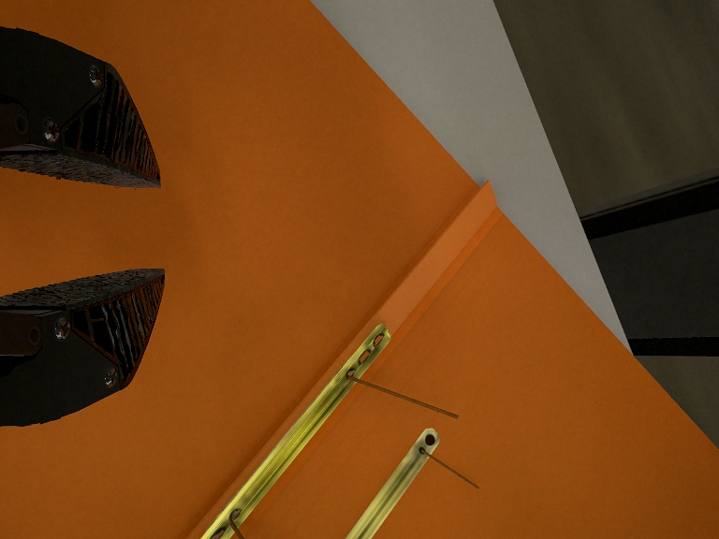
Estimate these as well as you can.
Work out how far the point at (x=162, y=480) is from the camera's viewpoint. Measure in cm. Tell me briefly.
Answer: 25 cm from the camera.
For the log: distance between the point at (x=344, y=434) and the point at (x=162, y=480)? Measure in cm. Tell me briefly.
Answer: 8 cm
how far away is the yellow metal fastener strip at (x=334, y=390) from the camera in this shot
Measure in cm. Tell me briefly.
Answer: Approximately 27 cm.
